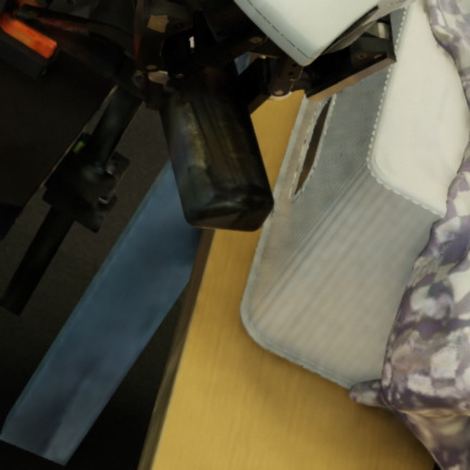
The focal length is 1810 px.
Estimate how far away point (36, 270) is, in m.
1.18
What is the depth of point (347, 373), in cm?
116.4
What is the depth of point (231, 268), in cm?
118.5
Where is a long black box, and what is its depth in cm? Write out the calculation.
Location: (210, 155)
Edge pixels: (172, 166), (257, 141)
Size in pixels = √((257 - 172)² + (166 - 141)²) = 89 px
Real size ≈ 4.7 cm
Distance = focal length × real size / size in pixels = 1810 × 4.7 / 89 = 95.6 cm
